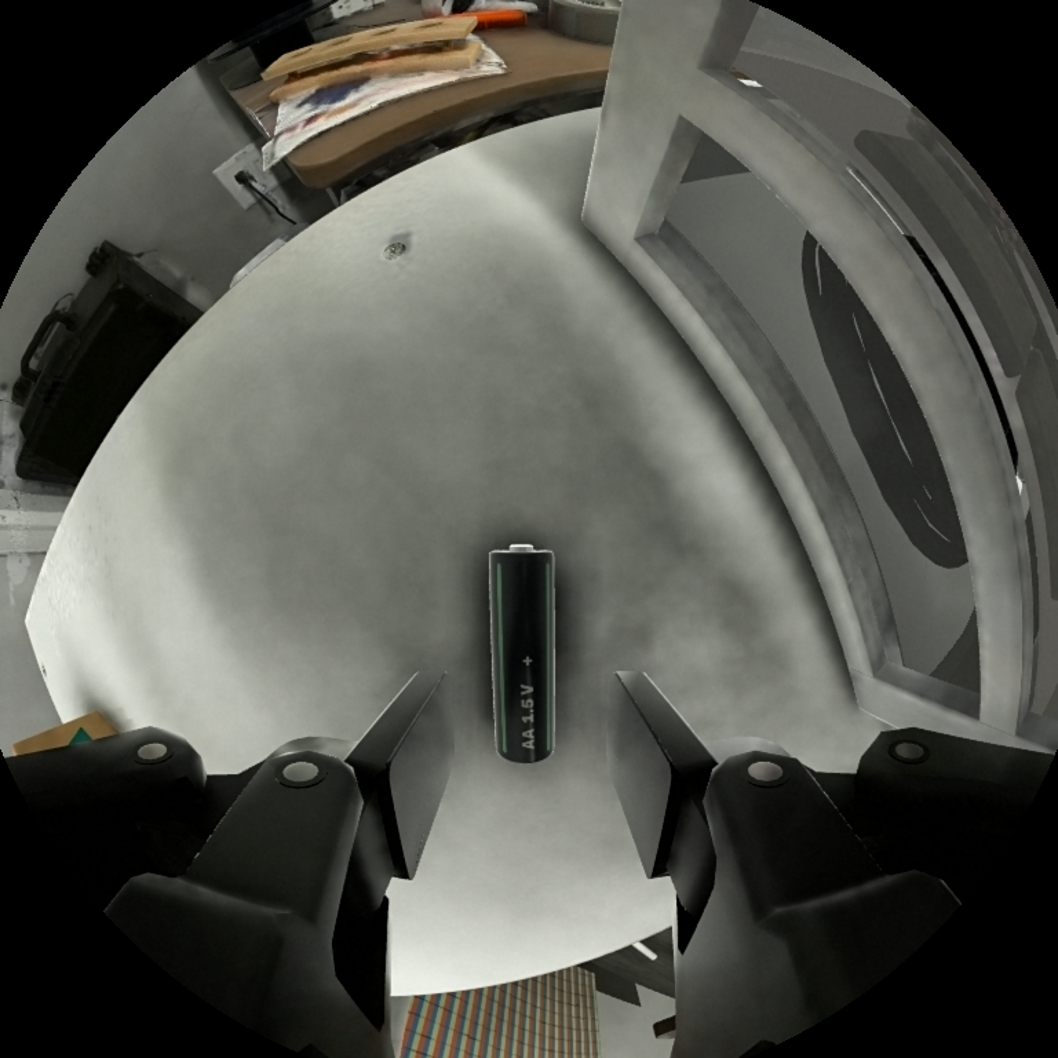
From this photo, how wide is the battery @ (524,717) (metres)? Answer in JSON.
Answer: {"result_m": 0.014}
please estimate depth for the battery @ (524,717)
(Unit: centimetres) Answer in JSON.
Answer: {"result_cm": 7.9}
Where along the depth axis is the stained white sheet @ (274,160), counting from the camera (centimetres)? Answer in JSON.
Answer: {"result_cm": 16.6}
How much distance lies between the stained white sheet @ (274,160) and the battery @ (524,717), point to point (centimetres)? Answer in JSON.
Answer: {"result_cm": 40.0}
